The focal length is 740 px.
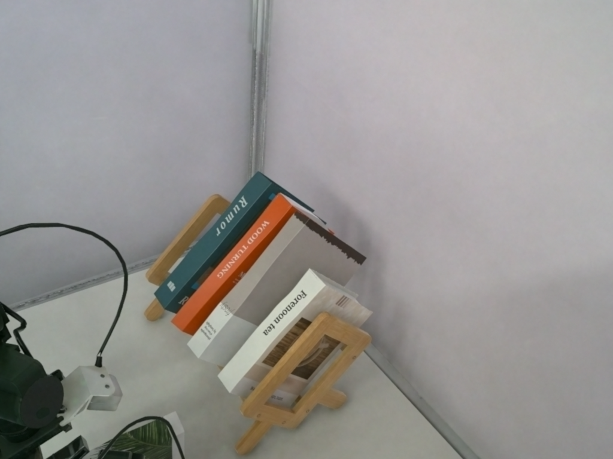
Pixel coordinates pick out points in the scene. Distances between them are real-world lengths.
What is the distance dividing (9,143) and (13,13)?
230mm

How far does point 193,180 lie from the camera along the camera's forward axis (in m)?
1.555

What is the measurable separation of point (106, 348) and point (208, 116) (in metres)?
0.494

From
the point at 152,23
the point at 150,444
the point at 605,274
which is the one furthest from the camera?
the point at 152,23

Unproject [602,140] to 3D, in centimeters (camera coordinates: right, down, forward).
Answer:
(33.7, -10.2, 84.2)

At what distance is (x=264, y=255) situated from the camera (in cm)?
113.0

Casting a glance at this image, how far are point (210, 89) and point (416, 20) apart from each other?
0.532 metres

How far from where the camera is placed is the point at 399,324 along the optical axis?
1313mm

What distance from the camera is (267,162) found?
156.4 cm

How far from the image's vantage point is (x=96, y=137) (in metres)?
1.366

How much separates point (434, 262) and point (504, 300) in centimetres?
14.8

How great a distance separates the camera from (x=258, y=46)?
1.397 metres

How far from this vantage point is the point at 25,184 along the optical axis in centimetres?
133.9

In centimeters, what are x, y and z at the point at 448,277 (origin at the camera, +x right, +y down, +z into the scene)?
(22.1, 7.5, 115.1)

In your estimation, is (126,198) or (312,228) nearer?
(312,228)

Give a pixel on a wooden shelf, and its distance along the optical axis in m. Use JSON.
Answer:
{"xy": [251, 410], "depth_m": 1.115}

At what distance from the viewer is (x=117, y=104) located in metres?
1.352

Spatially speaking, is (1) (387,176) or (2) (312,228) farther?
(1) (387,176)
